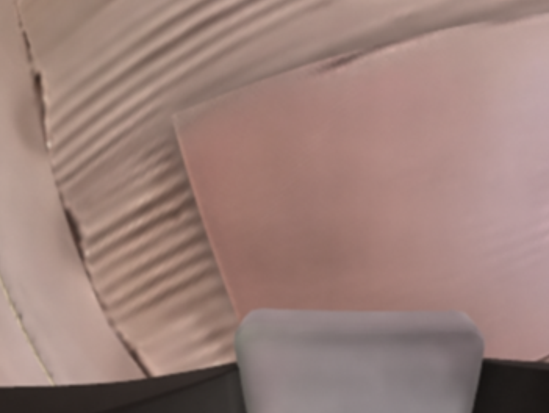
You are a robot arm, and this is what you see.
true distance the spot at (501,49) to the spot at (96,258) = 16 cm
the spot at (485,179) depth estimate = 10 cm
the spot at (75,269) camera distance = 14 cm
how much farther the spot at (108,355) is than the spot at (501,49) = 5 cm
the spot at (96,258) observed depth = 14 cm
